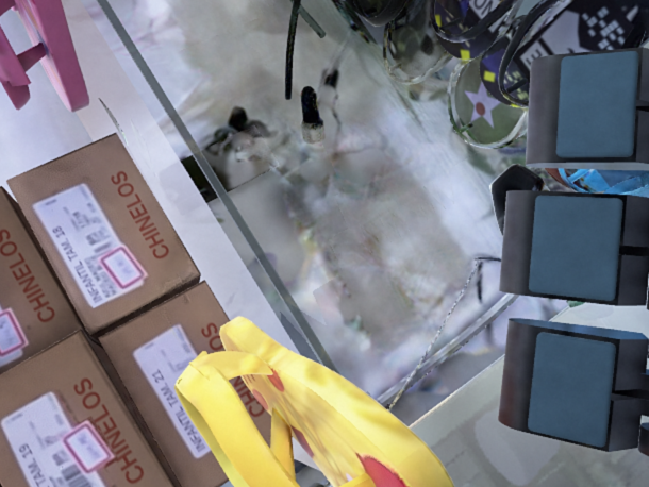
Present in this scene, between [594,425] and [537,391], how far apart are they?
0.042ft

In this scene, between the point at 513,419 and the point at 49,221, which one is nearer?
the point at 513,419

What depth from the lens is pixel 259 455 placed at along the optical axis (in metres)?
0.17

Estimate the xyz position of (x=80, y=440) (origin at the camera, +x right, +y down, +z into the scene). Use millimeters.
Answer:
(-115, 93, 282)

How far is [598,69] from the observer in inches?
4.97

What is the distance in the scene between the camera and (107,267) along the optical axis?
316 millimetres

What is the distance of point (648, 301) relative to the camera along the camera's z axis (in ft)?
0.44

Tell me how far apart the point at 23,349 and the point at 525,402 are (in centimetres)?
25.6

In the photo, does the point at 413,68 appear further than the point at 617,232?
Yes

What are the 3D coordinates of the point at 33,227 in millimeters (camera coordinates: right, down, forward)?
(-152, -9, 313)

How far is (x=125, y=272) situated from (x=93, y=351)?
1.74 inches

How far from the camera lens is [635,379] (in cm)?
13.0

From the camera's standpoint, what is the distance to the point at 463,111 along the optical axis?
20.43 inches

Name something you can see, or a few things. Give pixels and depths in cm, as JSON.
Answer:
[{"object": "yellow sandal", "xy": [319, 406], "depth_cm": 16.4}]

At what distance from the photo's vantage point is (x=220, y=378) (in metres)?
0.19

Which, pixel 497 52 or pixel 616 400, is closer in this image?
pixel 616 400

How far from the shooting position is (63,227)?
31.6 centimetres

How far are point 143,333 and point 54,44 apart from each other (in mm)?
150
